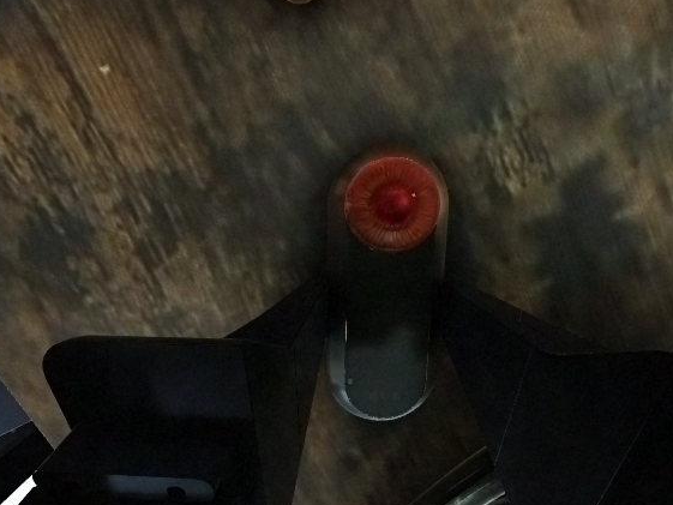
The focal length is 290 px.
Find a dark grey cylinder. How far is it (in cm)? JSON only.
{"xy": [374, 304], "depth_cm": 9.3}
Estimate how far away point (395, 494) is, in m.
0.133
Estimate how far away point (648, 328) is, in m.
0.122
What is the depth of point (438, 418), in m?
0.127
